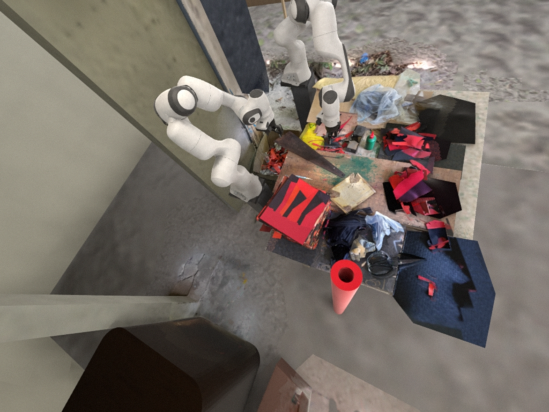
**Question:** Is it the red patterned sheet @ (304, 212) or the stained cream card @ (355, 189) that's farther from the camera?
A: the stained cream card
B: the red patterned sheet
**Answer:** A

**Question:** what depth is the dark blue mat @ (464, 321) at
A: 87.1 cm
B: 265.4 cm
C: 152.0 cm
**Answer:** A

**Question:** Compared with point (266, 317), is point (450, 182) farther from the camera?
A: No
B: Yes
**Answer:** A

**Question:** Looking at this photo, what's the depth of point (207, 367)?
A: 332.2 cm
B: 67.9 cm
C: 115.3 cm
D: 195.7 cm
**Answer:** C

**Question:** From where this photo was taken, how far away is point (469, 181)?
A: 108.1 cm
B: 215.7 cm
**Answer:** A

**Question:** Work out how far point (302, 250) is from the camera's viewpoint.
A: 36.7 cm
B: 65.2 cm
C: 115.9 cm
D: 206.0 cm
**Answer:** C

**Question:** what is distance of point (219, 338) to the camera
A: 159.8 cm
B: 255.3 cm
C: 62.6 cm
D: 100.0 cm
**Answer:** A

